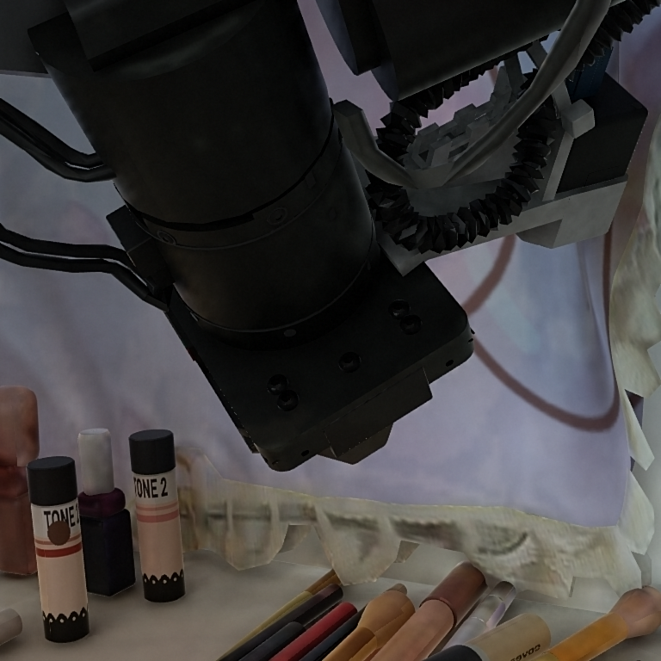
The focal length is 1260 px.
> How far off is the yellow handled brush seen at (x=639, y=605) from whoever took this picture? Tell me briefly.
Close to 48.3 centimeters.
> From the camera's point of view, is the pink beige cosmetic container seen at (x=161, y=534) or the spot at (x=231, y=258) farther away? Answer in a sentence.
That would be the pink beige cosmetic container seen at (x=161, y=534).
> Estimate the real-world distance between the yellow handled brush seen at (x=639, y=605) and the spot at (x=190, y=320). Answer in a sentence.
The distance is about 23.4 centimeters.
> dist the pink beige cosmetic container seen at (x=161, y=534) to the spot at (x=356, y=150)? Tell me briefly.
Best guess: 30.9 centimeters.
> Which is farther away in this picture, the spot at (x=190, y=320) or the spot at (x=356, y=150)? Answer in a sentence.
That would be the spot at (x=190, y=320).
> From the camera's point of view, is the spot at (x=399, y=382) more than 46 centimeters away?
no
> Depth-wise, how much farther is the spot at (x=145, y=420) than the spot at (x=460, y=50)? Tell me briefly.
Around 34.3 centimeters, I think.
